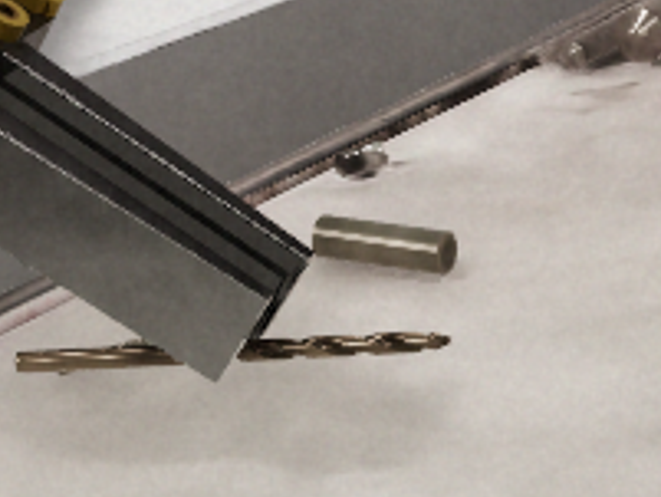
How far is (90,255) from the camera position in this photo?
1.711 ft

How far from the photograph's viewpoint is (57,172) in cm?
51.7

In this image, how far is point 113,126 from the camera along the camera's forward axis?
540 mm

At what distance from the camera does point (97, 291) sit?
1.719ft

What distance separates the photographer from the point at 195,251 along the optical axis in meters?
0.516

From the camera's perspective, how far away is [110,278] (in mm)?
522

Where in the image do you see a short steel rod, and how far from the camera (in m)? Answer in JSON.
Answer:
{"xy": [360, 245], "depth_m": 0.651}

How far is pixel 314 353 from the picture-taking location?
0.534 meters
